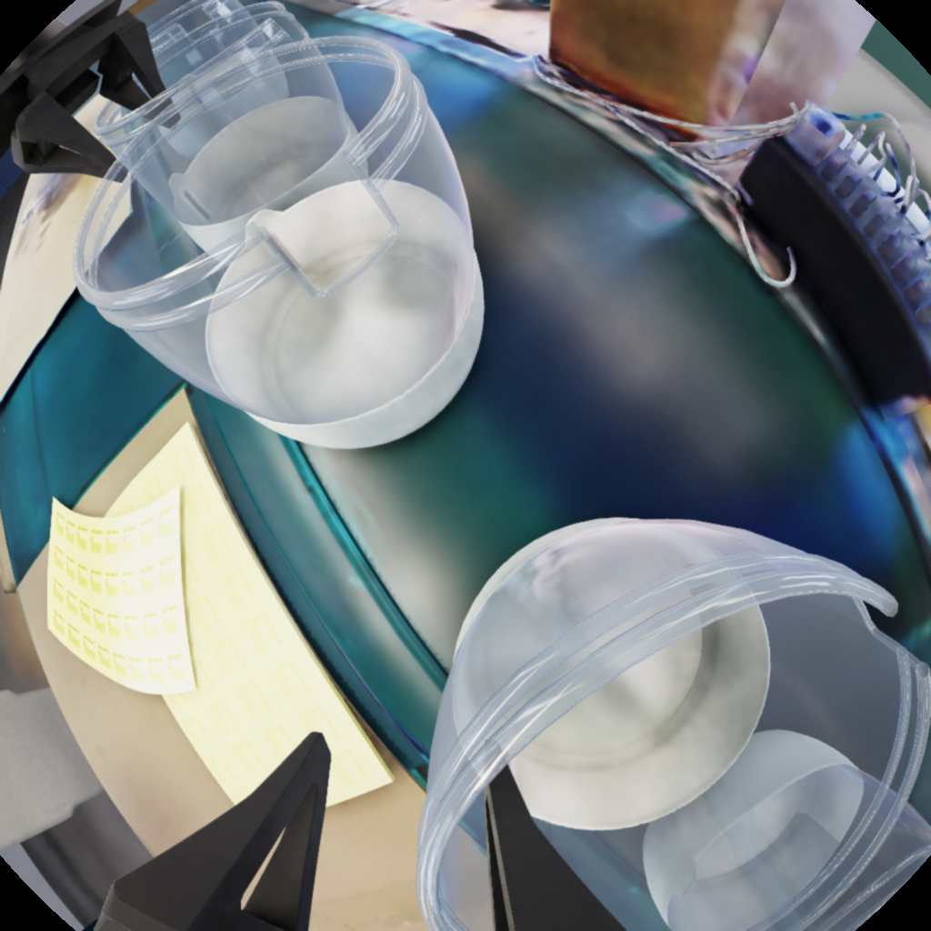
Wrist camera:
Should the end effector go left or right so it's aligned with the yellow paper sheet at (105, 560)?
For the yellow paper sheet at (105, 560), it's left.
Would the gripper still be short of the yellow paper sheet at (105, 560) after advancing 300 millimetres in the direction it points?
No.
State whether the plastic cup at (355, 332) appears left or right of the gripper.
The answer is left.
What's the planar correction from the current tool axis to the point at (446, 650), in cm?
Move 0.6 centimetres right and 7.8 centimetres down.
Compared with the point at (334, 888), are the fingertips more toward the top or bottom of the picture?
The fingertips are closer to the top edge than the point at (334, 888).
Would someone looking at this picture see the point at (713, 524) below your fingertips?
No.
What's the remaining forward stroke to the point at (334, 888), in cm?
0.7 centimetres forward.
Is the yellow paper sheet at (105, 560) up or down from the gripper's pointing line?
The gripper should go down.
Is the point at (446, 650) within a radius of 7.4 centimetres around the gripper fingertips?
No.
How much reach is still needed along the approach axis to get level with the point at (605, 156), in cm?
About 30.0 centimetres, forward only.
